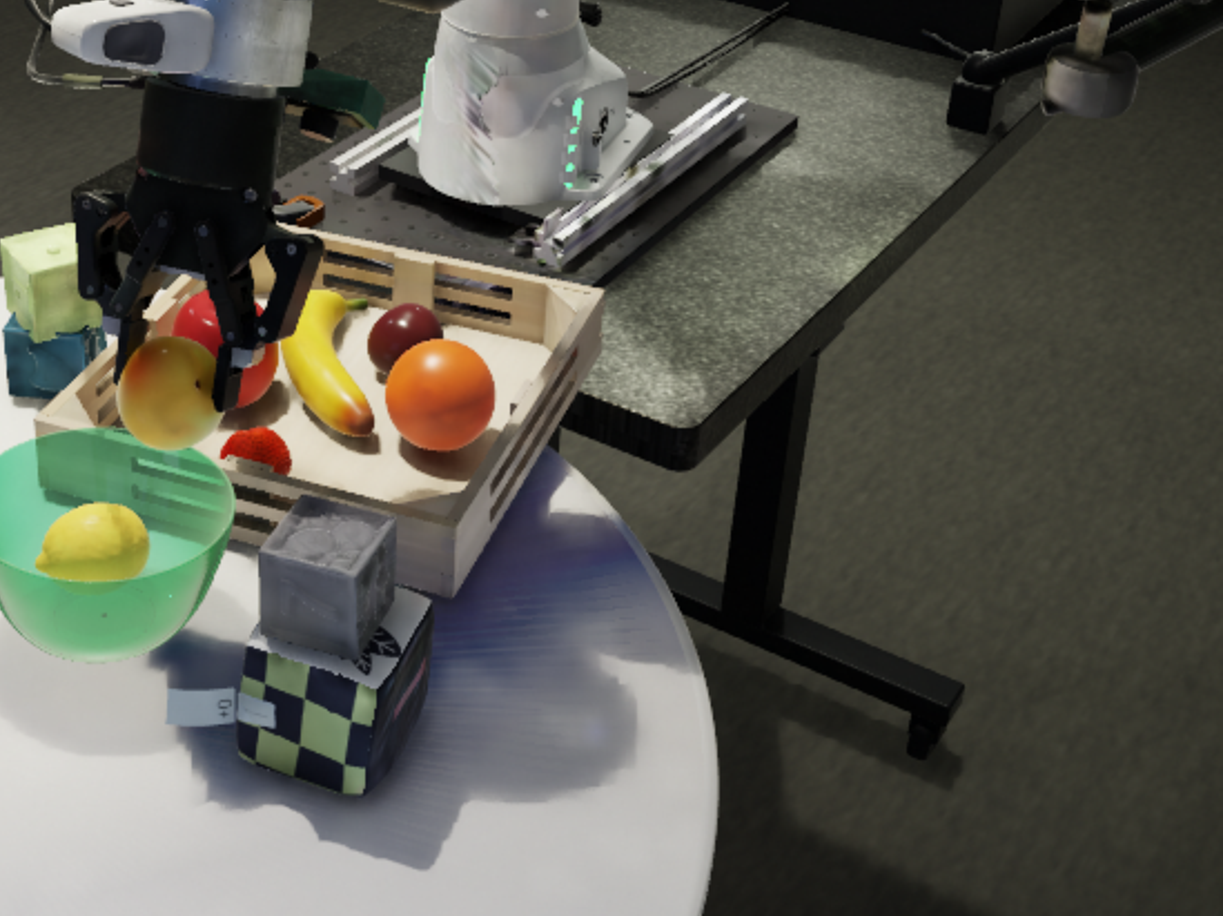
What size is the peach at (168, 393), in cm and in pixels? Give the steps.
Physical size ~ 6.1 cm
Opposite edges: (159, 336), (177, 450)
Size in the image = sqrt((177 - 159)**2 + (450 - 336)**2) = 115 px
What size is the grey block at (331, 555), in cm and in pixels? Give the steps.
Physical size ~ 7.5 cm
Opposite edges: (307, 648), (345, 503)
Size in the image = sqrt((345 - 307)**2 + (648 - 503)**2) = 150 px
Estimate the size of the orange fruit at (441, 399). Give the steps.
Physical size ~ 7.1 cm
Opposite edges: (441, 338), (441, 449)
Size in the image = 449 - 338 = 111 px
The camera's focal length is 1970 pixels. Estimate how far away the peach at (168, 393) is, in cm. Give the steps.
Depth = focal length * physical size / size in the image = 1970 * 6.1 / 115 = 104.5 cm
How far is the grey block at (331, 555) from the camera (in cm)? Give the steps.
Depth = focal length * physical size / size in the image = 1970 * 7.5 / 150 = 98.5 cm
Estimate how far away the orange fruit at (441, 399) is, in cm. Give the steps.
Depth = focal length * physical size / size in the image = 1970 * 7.1 / 111 = 126.0 cm
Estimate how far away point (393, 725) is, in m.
1.01
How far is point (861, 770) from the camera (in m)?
2.54
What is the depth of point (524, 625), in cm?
113.6
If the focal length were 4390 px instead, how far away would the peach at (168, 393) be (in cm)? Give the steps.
Depth = focal length * physical size / size in the image = 4390 * 6.1 / 115 = 232.9 cm
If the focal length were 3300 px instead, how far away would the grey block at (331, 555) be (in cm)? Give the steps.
Depth = focal length * physical size / size in the image = 3300 * 7.5 / 150 = 165.0 cm
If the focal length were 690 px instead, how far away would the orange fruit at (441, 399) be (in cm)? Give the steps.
Depth = focal length * physical size / size in the image = 690 * 7.1 / 111 = 44.1 cm
